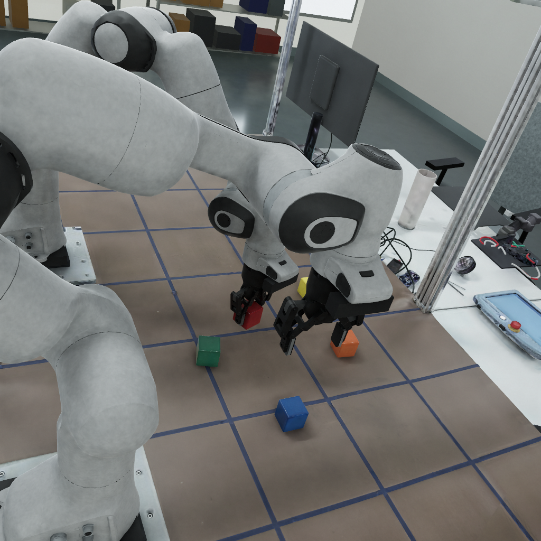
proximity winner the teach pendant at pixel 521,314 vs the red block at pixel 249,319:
The red block
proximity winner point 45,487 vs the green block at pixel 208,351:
Point 45,487
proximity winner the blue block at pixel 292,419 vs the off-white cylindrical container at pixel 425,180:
The blue block
